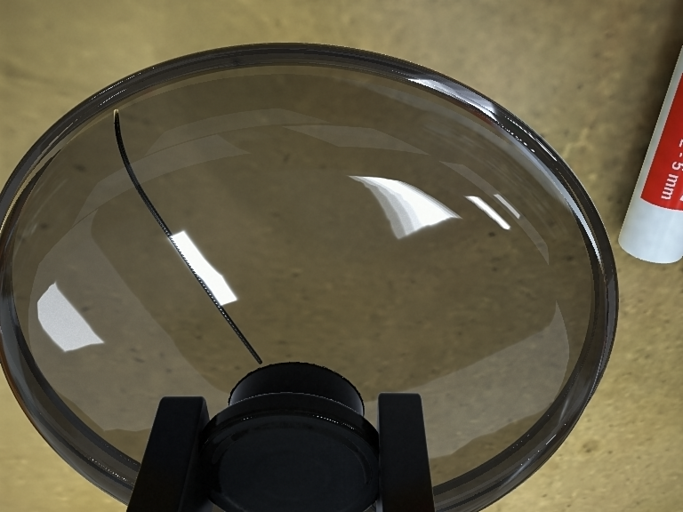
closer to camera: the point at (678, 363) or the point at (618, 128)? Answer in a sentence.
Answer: Between the point at (678, 363) and the point at (618, 128), the one more in the foreground is the point at (618, 128).
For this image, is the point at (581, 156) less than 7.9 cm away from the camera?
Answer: No
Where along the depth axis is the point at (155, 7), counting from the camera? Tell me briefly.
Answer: The depth at the point at (155, 7) is 15.5 cm.
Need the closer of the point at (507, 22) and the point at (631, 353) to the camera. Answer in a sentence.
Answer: Checking the point at (507, 22) against the point at (631, 353), the one with less depth is the point at (507, 22).
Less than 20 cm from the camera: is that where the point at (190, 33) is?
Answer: Yes
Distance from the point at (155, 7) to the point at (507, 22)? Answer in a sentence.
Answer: The straight-line distance between the point at (507, 22) and the point at (155, 7) is 9.0 cm.
